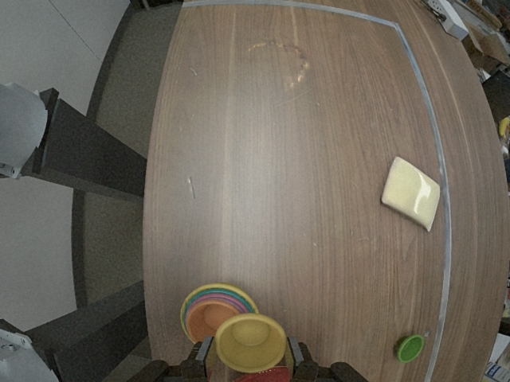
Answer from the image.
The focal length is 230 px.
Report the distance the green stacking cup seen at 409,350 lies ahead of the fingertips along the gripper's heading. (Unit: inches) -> 4.6 inches more.
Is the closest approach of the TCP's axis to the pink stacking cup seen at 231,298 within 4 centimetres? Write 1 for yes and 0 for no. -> 1
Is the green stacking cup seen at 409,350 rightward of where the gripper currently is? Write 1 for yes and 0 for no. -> 1
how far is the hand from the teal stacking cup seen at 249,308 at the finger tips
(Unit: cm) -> Something like 7.0 centimetres.
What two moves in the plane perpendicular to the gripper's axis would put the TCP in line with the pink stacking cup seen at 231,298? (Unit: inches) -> Shift 0.8 inches to the left and 0.8 inches up.
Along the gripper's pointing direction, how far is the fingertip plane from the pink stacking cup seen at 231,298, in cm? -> Close to 6.5 centimetres.
